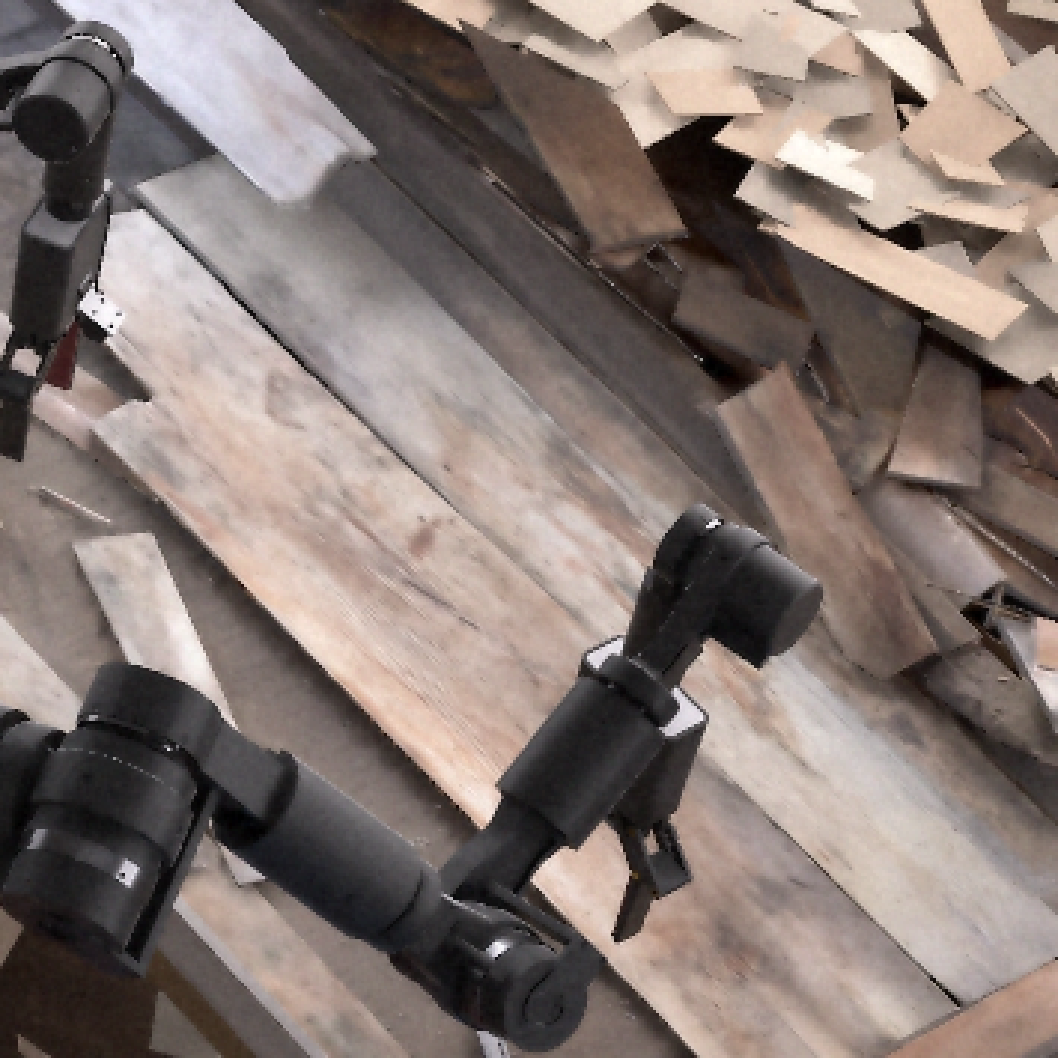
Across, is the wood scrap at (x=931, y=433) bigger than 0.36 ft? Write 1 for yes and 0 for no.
0
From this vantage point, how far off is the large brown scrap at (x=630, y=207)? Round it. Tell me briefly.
Its depth is about 15 ft.
